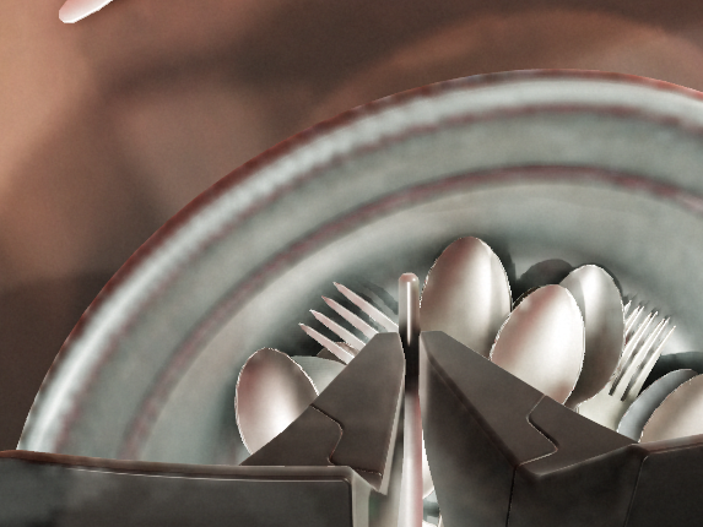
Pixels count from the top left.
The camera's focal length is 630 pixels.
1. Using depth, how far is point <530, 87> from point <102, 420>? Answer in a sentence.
The vector from point <530, 87> to point <102, 420> has a length of 13.7 cm.
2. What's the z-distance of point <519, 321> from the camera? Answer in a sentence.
The camera is separated from point <519, 321> by 23.7 cm.
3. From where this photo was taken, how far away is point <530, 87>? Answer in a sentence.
Point <530, 87> lies at roughly 14.1 cm from the camera.
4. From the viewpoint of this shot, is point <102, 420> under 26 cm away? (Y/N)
Y
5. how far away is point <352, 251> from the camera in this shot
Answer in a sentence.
Point <352, 251> lies at roughly 21.2 cm from the camera.
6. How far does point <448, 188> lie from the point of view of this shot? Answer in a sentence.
In this image, the depth of point <448, 188> is roughly 17.3 cm.
